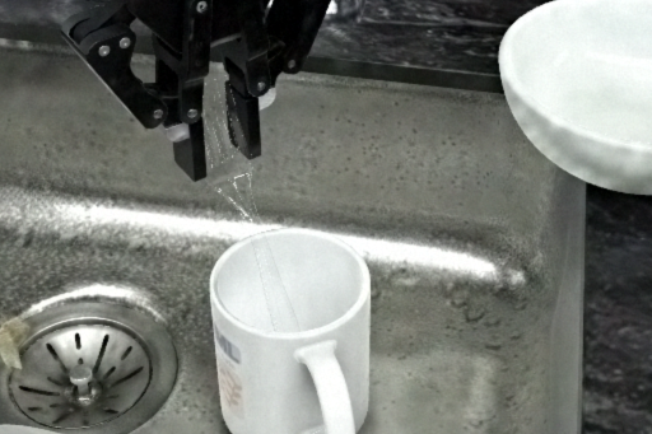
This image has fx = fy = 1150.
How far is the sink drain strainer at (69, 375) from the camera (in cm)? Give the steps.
True size ≈ 8.1 cm
Edge pixels: (12, 372), (148, 381)
Size in pixels = √((148 − 12)² + (381 − 372)²) = 136 px
Depth = focal length × true size / size in pixels = 1150 × 8.1 / 136 = 68.5 cm
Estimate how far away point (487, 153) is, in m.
0.665
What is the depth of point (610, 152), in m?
0.499
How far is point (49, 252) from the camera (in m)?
0.733
